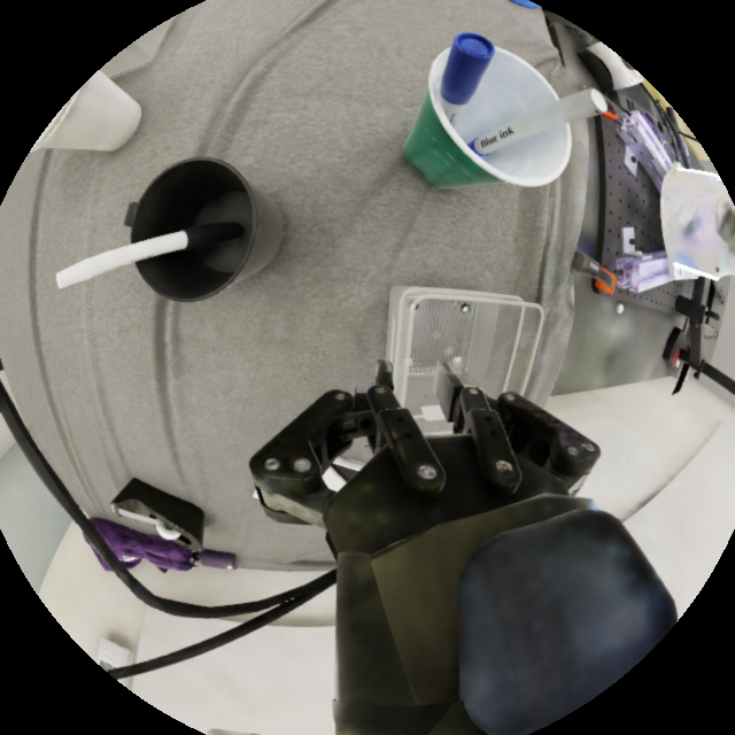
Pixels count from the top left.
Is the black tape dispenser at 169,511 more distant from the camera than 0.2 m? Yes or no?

yes

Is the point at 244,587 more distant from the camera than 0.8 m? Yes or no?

no

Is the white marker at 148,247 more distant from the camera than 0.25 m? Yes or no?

no

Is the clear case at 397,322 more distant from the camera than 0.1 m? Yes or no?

yes

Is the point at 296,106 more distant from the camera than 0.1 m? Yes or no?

yes

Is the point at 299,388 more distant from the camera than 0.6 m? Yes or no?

no

